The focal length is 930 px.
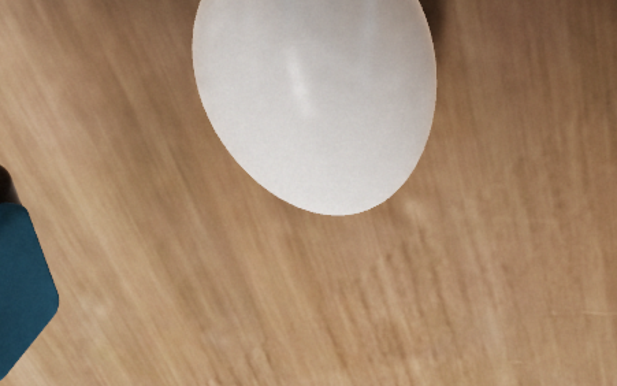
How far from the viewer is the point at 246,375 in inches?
11.02

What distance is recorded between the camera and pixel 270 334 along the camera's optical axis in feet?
0.880

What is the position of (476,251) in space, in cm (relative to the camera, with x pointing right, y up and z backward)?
(4.5, -1.5, -24.7)

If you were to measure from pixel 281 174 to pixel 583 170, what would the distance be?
92 mm

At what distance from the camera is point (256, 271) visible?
0.828ft

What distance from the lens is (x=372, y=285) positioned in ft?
0.838

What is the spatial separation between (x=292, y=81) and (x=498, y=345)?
14.0cm

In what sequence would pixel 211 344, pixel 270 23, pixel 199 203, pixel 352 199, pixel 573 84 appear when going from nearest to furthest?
1. pixel 270 23
2. pixel 352 199
3. pixel 573 84
4. pixel 199 203
5. pixel 211 344

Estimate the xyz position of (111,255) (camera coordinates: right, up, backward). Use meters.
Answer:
(-0.053, -0.017, -0.249)

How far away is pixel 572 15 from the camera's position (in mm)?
203

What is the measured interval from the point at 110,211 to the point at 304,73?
9.7 centimetres

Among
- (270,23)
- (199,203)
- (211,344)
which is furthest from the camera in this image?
(211,344)

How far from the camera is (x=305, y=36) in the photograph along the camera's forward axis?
0.158 metres

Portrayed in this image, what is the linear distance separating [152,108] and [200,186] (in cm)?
2.5

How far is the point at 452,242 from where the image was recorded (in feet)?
0.805

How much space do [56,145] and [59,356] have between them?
78 millimetres

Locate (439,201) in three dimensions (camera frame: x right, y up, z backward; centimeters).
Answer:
(3.3, -0.2, -23.6)

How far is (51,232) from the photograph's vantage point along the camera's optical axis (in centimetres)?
24.3

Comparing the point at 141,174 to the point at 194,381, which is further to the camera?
the point at 194,381

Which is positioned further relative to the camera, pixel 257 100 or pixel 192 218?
pixel 192 218

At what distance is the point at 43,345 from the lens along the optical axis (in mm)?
272

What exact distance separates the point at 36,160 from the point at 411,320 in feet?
0.367
